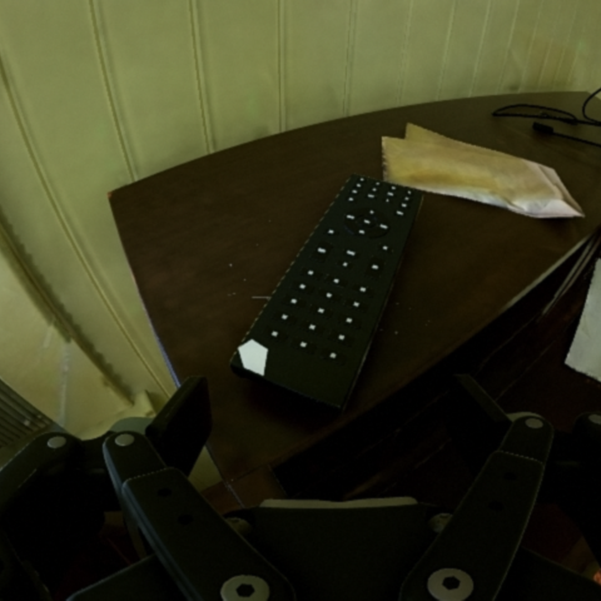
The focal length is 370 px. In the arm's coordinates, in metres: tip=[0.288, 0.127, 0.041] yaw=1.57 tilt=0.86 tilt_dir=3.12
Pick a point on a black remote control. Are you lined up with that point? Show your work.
Black remote control: pixel (322, 286)
Spot straight below the gripper: (327, 396)
Error right in the picture ≈ -0.002 m
Error up in the picture ≈ 0.057 m
Picture right, in the arm's axes = (cos(yaw), sin(yaw)) = (cos(1.57), sin(1.57)) = (0.001, 1.000)
Picture up, in the arm's axes = (-sin(yaw), cos(yaw)) = (-1.000, 0.001)
Move = error right × picture right + error up × picture up = -0.002 × (0.001, 1.000) + 0.057 × (-1.000, 0.001) = (-0.057, -0.002) m
New position = tip + move = (0.288, 0.127) + (-0.057, -0.002) = (0.231, 0.125) m
Length of the move = √((-0.057)² + (-0.002)²) = 0.057 m
Lined up (within 0.02 m)? 0.057 ≥ 0.02, so no
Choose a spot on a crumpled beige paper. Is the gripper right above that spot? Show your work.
Crumpled beige paper: pixel (452, 167)
Spot straight below the gripper: (327, 396)
Error right in the picture ≈ 0.114 m
Error up in the picture ≈ 0.213 m
Picture right, in the arm's axes = (cos(yaw), sin(yaw)) = (cos(1.57), sin(1.57)) = (0.001, 1.000)
Picture up, in the arm's axes = (-sin(yaw), cos(yaw)) = (-1.000, 0.001)
Move = error right × picture right + error up × picture up = 0.114 × (0.001, 1.000) + 0.213 × (-1.000, 0.001) = (-0.213, 0.114) m
New position = tip + move = (0.288, 0.127) + (-0.213, 0.114) = (0.075, 0.241) m
Length of the move = √((-0.213)² + 0.114²) = 0.242 m
Lined up (within 0.02 m)? 0.242 ≥ 0.02, so no
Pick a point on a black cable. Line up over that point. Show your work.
Black cable: pixel (540, 128)
Spot straight below the gripper: (327, 396)
Error right in the picture ≈ 0.282 m
Error up in the picture ≈ 0.348 m
Picture right, in the arm's axes = (cos(yaw), sin(yaw)) = (cos(1.57), sin(1.57)) = (0.001, 1.000)
Picture up, in the arm's axes = (-sin(yaw), cos(yaw)) = (-1.000, 0.001)
Move = error right × picture right + error up × picture up = 0.282 × (0.001, 1.000) + 0.348 × (-1.000, 0.001) = (-0.348, 0.282) m
New position = tip + move = (0.288, 0.127) + (-0.348, 0.282) = (-0.060, 0.409) m
Length of the move = √((-0.348)² + 0.282²) = 0.448 m
Lined up already (within 0.02 m)? 0.448 ≥ 0.02, so no
